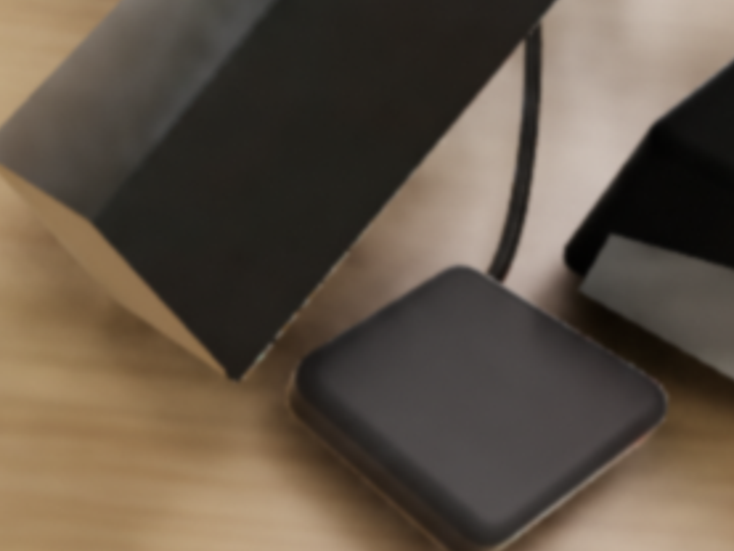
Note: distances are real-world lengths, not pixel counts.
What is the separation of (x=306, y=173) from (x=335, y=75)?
0.011m

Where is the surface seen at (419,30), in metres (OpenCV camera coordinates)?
(0.006, -0.026, 0.161)

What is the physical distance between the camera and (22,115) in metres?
0.176

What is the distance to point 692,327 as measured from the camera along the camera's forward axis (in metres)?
0.205

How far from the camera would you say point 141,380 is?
0.193m

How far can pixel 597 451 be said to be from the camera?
19.1 centimetres

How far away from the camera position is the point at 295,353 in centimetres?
20.0

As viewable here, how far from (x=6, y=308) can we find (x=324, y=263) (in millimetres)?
51

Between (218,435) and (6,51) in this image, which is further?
(6,51)

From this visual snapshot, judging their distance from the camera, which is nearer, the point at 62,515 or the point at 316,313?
the point at 62,515

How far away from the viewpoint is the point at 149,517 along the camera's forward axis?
18.4 centimetres

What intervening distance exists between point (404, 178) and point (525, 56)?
69 millimetres

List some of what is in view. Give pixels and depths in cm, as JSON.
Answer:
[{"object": "black angular stand", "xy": [308, 27], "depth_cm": 15.4}]

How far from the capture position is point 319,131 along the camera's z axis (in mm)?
159

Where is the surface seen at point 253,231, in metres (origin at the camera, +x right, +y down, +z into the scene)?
(-0.012, -0.005, 0.160)

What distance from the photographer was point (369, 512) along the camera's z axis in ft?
0.629
